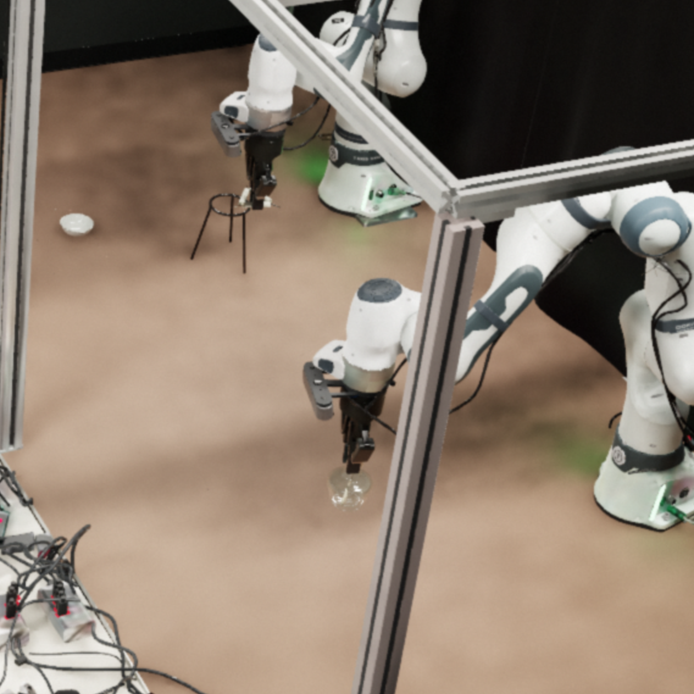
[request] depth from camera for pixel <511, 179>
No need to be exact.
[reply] 2.4 m
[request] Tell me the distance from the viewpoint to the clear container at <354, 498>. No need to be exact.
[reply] 3.7 m
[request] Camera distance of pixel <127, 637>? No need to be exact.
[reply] 3.5 m
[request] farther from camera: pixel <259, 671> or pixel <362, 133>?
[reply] pixel <259, 671>
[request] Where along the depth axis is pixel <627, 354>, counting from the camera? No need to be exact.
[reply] 3.8 m
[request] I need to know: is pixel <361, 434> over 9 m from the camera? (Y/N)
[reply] N
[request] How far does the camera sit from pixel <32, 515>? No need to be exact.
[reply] 3.7 m
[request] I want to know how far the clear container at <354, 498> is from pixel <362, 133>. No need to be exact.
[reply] 1.3 m
